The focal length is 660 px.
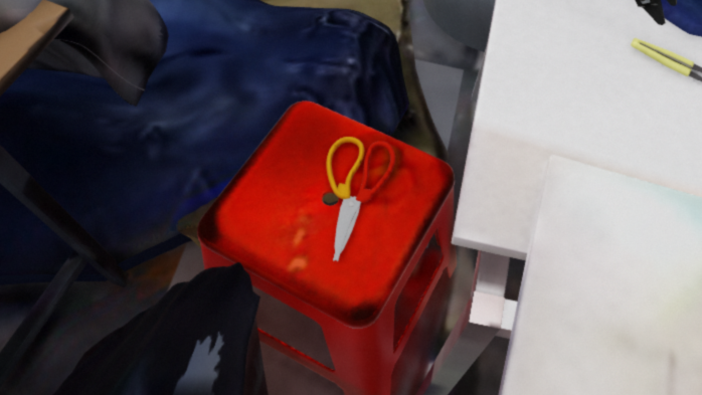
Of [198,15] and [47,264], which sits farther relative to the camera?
[198,15]

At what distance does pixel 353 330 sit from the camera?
34.98 inches

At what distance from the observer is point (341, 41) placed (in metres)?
1.406

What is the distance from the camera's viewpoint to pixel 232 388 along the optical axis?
71.2 centimetres

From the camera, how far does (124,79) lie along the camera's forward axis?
2.813 ft

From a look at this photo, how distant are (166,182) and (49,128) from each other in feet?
0.753

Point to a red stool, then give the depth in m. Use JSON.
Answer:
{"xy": [271, 242], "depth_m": 0.906}

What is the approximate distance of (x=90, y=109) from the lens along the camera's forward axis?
1.315 meters

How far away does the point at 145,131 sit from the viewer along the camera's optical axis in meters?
1.297

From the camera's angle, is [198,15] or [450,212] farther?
[198,15]

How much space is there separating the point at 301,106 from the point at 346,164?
0.121 metres

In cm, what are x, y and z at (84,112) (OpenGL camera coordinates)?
(-49.9, 16.6, -130.8)

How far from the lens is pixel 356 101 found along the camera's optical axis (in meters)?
1.370

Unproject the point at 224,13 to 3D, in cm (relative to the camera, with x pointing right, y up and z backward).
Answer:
(-27.2, 40.2, -144.6)

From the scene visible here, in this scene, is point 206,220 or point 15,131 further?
point 15,131

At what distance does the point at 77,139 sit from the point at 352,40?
0.567m

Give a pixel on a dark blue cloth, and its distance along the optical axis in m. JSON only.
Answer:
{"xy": [390, 99], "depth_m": 1.422}

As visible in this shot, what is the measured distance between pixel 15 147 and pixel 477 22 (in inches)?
37.61

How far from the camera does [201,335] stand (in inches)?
30.15
